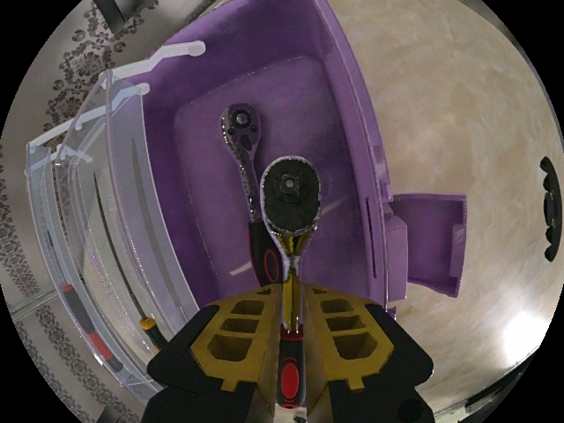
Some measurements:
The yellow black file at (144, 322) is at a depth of 10.7 cm.
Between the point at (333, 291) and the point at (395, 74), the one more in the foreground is the point at (333, 291).
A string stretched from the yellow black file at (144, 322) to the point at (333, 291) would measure 13.4 cm.
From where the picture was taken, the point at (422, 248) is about 7.6 cm away.
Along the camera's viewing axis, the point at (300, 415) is 21.6 cm out.
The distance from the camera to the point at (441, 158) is 10.7 cm.
